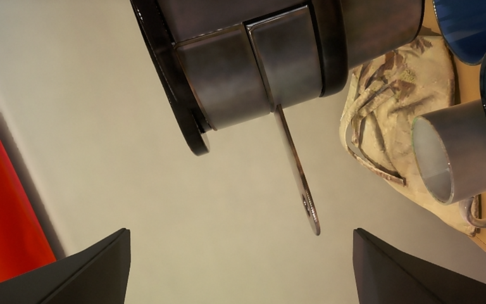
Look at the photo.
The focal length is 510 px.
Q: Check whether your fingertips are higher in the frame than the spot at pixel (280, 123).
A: Nope.
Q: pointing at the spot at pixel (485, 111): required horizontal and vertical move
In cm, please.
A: Right by 20.2 centimeters, up by 4.1 centimeters.
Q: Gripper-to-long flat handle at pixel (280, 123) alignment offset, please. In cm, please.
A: Right by 1.6 centimeters, up by 3.8 centimeters.
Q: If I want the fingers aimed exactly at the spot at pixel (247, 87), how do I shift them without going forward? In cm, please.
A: Right by 0.2 centimeters, up by 5.2 centimeters.
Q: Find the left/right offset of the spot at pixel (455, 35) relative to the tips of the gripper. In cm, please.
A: Right by 19.4 centimeters.
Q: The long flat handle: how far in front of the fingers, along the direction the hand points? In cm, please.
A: ~5.1 centimeters.
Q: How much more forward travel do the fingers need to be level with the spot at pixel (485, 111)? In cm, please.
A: ~26.5 centimeters.
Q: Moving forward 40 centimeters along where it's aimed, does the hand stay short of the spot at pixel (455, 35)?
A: Nope.
